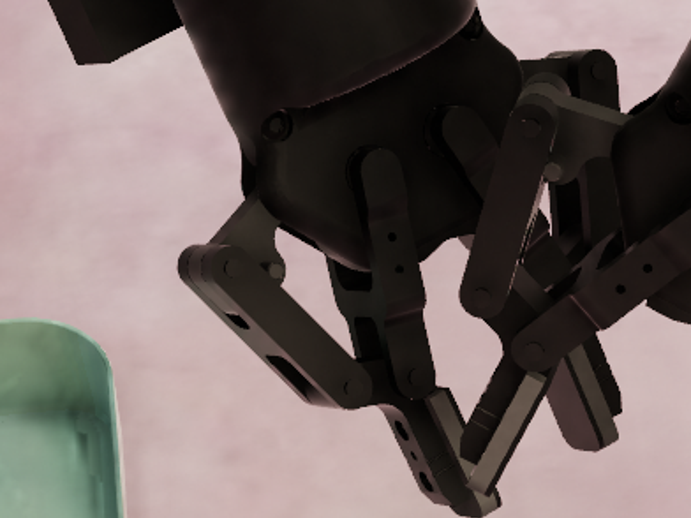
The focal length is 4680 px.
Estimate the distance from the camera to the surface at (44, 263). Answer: Approximately 5.1 feet.
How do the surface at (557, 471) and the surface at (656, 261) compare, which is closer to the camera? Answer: The surface at (656, 261).
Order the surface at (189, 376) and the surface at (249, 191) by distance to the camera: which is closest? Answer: The surface at (249, 191).
